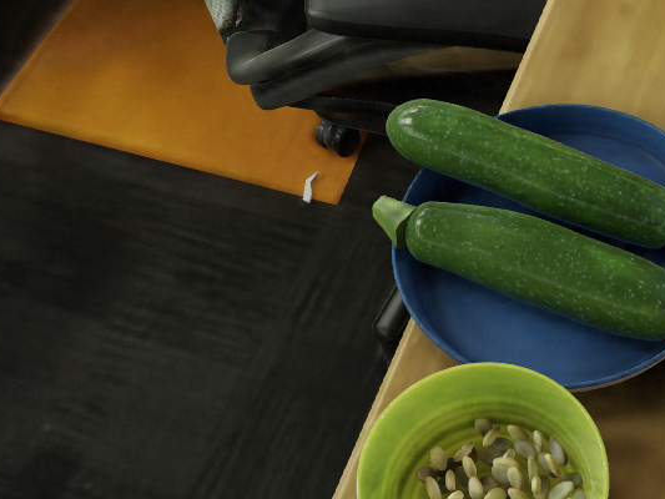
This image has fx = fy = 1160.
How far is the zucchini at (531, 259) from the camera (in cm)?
63.5
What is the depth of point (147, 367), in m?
1.54
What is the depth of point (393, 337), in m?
1.39
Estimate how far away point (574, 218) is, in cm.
64.5
